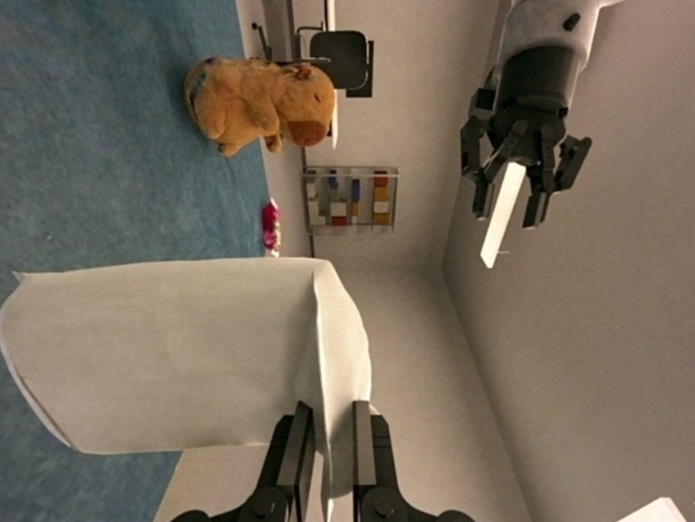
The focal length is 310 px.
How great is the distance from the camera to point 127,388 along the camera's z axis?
0.12m

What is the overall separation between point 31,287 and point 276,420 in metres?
0.11

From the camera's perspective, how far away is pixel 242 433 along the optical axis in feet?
0.46

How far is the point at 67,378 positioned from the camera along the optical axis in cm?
12.1

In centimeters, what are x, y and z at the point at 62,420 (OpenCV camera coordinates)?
(-12.5, 7.0, 13.3)

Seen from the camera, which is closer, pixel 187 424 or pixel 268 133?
pixel 187 424

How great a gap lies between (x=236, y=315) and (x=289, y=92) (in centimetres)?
43.3

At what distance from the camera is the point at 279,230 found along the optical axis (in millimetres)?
877

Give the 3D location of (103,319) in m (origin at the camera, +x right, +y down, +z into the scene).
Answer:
(-0.087, 0.021, 0.110)

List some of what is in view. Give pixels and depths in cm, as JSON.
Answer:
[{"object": "brown capybara plush", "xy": [240, 117], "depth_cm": 48.6}, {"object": "white pouch", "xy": [160, 355], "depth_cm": 11.4}, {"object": "pink snack bag", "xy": [267, 217], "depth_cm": 86.7}]

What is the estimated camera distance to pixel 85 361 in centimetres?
11.7

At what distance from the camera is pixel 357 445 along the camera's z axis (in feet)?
0.32

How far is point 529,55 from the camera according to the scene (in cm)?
31.6

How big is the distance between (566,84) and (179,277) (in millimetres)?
385

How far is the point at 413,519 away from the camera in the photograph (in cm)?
7.9

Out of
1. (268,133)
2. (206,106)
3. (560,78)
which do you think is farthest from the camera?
(268,133)

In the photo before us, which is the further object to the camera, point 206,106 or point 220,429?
point 206,106

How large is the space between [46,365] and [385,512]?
0.14 m
